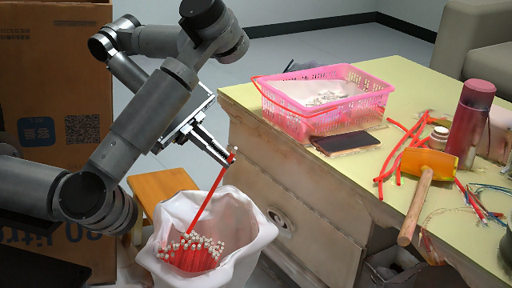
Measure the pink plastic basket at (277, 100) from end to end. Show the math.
Actual size ≈ 33.7 cm
Edges: (262, 112), (388, 94)
Size in pixels = sqrt((388 - 262)^2 + (112 - 94)^2) = 127 px
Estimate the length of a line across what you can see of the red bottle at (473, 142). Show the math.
Actual size ≈ 9.8 cm
Edges: (448, 135), (490, 147)
Size in pixels = sqrt((490 - 448)^2 + (147 - 135)^2) = 44 px
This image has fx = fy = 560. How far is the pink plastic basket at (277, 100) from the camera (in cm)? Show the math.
Distance = focal length * actual size / size in pixels = 560 * 33.7 / 127 = 148.6 cm
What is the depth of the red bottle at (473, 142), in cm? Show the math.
Distance = focal length * actual size / size in pixels = 560 * 9.8 / 44 = 124.7 cm
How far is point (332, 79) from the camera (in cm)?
159.3
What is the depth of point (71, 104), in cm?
129.4
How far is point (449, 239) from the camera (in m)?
1.086
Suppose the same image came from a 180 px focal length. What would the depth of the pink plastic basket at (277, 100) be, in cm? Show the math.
Distance = focal length * actual size / size in pixels = 180 * 33.7 / 127 = 47.8 cm
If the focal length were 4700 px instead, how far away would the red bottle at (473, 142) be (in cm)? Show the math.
Distance = focal length * actual size / size in pixels = 4700 * 9.8 / 44 = 1046.8 cm
